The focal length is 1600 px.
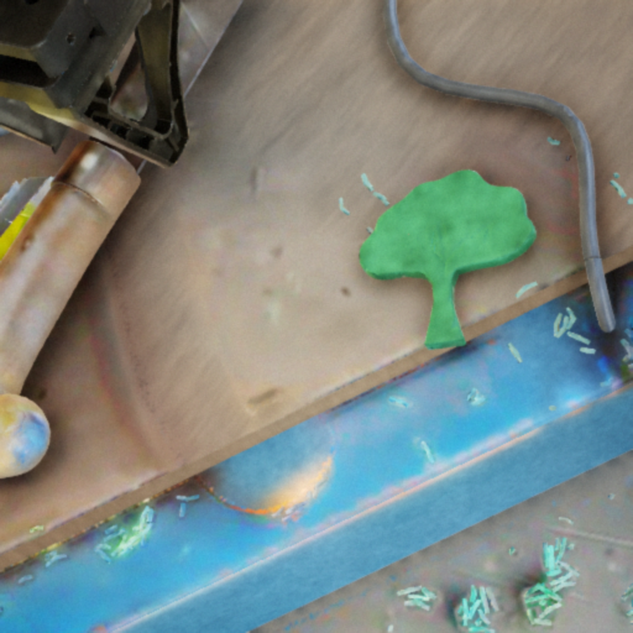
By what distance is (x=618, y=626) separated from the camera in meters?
0.46

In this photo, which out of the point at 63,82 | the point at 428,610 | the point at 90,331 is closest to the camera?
the point at 63,82

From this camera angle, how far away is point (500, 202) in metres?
0.48

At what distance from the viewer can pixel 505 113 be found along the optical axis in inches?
19.77

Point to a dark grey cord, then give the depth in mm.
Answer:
[517, 99], 497 mm

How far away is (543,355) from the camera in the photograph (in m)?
0.46

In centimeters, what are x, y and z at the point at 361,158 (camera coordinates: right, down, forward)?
(1.4, -5.0, 51.2)

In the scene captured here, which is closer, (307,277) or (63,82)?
(63,82)

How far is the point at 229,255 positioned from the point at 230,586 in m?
0.11

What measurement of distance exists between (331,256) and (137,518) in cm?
10.0

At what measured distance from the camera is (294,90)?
1.755 feet

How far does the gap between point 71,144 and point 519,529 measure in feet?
0.68

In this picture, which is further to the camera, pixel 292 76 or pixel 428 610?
pixel 292 76

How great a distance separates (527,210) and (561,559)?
0.343 ft

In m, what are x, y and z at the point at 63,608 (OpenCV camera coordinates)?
(-0.075, 0.087, 0.473)

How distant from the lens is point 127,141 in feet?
1.58

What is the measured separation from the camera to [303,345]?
0.48 m

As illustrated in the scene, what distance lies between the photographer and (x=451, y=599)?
0.48m
